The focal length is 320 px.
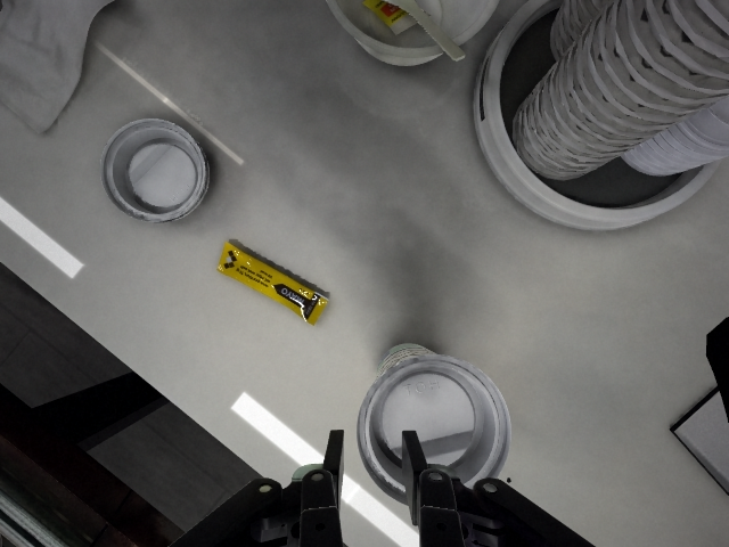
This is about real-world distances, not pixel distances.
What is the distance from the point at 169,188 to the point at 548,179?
13.84 inches

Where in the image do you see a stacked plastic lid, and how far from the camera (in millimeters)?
[685, 157], 258 millimeters

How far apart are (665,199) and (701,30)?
0.179 metres

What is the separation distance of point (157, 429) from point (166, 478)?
178mm

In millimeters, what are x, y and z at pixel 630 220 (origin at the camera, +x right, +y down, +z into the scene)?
(233, -46, 281)

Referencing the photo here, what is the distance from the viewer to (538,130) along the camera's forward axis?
262 millimetres

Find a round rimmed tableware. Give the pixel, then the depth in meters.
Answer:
(131, 188), 0.302 meters

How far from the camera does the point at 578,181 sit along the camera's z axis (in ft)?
0.961

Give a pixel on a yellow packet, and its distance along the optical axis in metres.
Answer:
[316, 302], 0.304 metres

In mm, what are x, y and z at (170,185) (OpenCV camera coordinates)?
(-182, -83, 301)

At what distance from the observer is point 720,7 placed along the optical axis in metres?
0.138

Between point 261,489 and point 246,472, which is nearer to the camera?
point 261,489

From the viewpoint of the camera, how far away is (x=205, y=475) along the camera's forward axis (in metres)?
1.149

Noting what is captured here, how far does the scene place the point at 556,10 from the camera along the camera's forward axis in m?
0.297

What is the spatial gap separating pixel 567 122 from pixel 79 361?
5.100 feet

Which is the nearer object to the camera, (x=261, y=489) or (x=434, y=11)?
(x=261, y=489)

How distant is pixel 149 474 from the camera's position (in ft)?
3.770

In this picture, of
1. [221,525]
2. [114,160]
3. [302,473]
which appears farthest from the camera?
[114,160]

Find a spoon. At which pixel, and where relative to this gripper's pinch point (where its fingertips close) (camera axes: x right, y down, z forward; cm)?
[453,52], offset (6.5, -26.1, 8.3)

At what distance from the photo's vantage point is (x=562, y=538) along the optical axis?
92mm

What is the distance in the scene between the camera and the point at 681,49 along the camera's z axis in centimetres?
15.7
